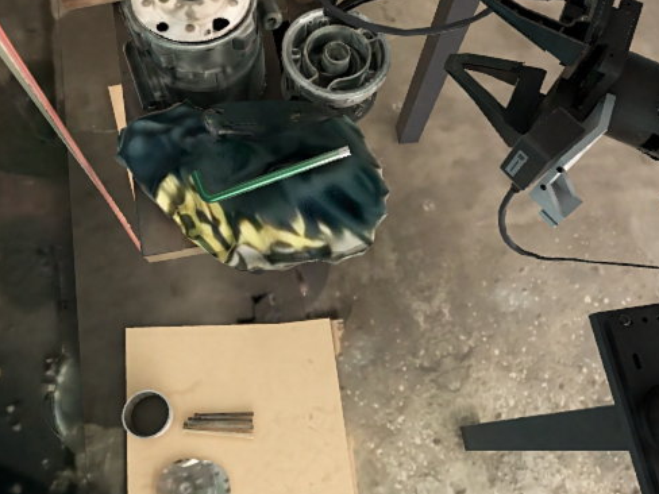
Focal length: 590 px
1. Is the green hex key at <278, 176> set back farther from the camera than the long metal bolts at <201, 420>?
No
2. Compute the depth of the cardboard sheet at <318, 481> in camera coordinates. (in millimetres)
~997 millimetres
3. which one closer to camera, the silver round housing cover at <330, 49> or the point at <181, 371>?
The silver round housing cover at <330, 49>
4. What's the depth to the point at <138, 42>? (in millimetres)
~499 millimetres
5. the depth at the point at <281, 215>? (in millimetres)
~518 millimetres
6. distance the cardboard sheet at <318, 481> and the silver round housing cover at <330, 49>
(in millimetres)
~725 millimetres
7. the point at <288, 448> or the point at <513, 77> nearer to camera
The point at <513, 77>
